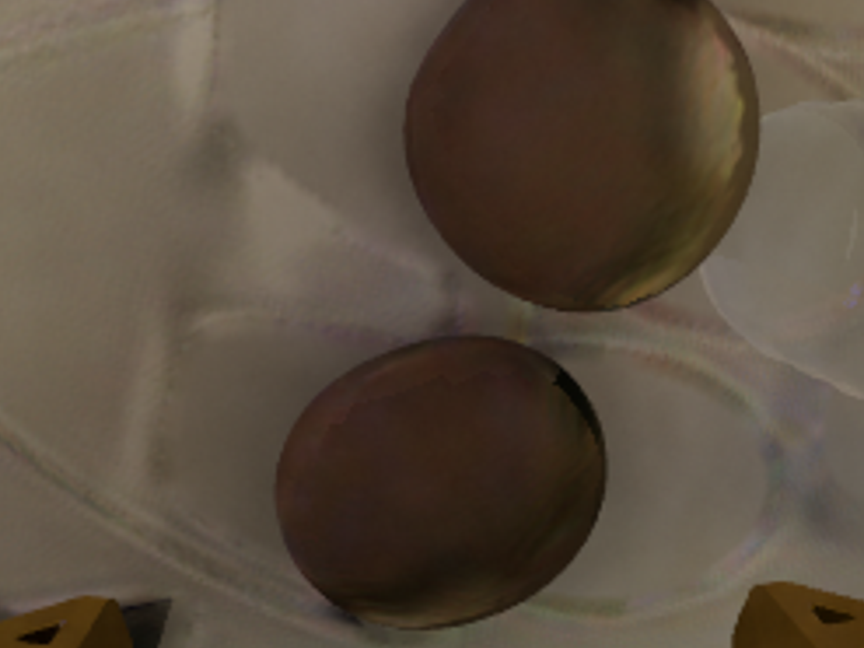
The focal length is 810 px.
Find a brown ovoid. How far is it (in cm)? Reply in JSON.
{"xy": [463, 485], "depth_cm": 12.0}
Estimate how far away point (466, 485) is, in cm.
12.0
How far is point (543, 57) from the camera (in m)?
0.11
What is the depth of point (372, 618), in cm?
12.9
